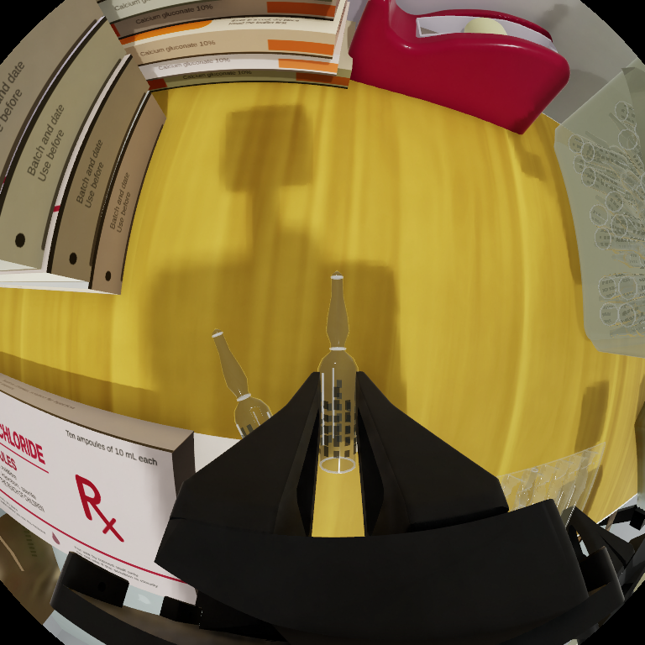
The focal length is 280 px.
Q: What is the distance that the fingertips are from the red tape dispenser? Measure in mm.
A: 191 mm
